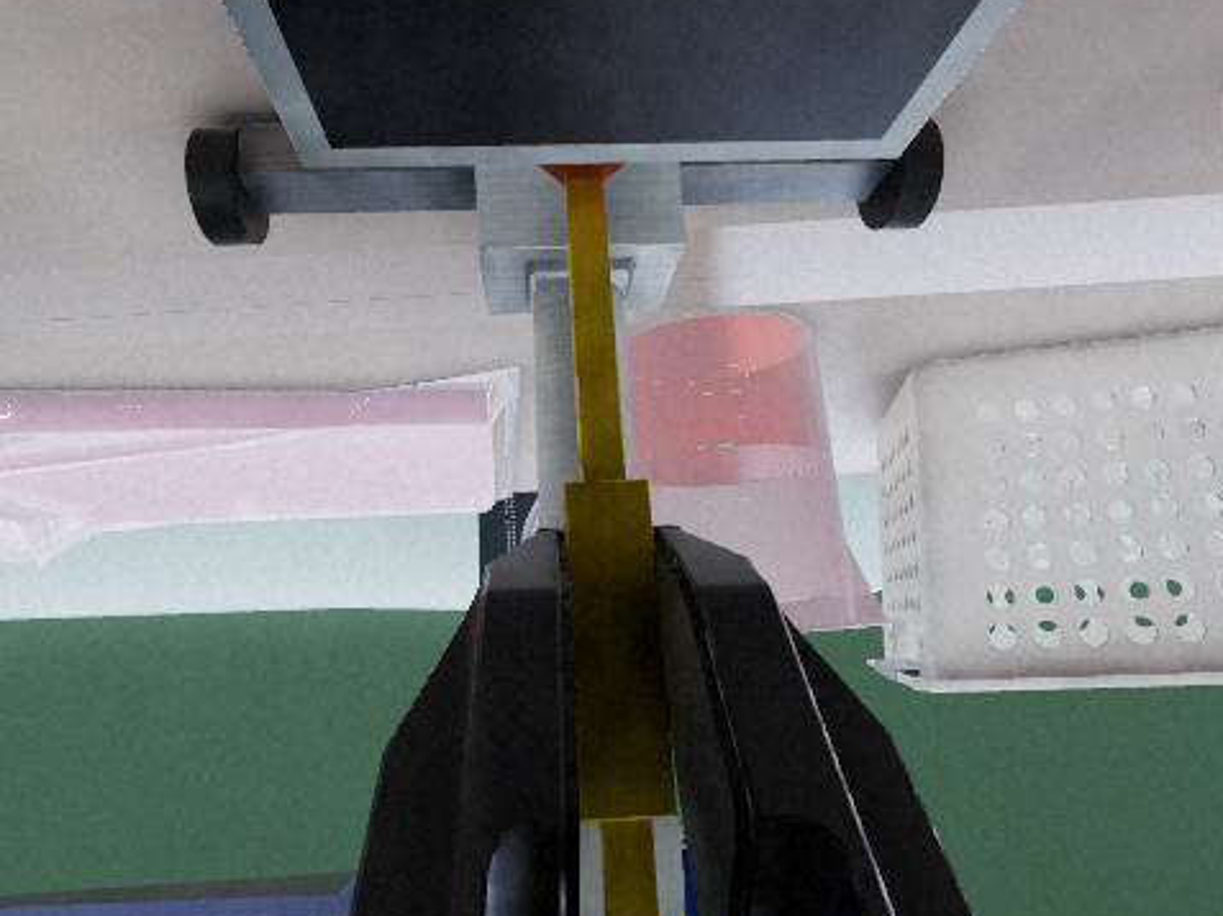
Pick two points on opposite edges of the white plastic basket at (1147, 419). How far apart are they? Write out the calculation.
Real size ~ 14.5 cm
Opposite edges: (1205, 328), (1215, 684)
Size in pixels = sqrt((1215 - 1205)**2 + (684 - 328)**2) = 356 px
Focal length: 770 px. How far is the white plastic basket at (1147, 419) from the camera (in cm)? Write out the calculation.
Distance from the camera = focal length * real size / size in pixels = 770 * 14.5 / 356 = 31.4 cm
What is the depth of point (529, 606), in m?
0.07
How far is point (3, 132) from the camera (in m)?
0.17
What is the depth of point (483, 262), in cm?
15.2
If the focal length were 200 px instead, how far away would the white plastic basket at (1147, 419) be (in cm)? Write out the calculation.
Distance from the camera = focal length * real size / size in pixels = 200 * 14.5 / 356 = 8.1 cm
